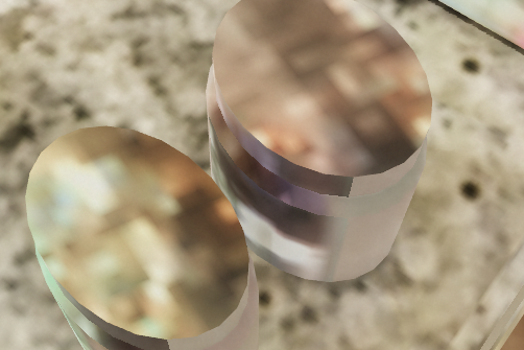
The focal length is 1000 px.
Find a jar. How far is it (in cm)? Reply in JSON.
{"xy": [132, 210], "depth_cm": 18.9}
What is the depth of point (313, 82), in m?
0.20
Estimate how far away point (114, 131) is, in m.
0.20
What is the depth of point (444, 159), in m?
0.26
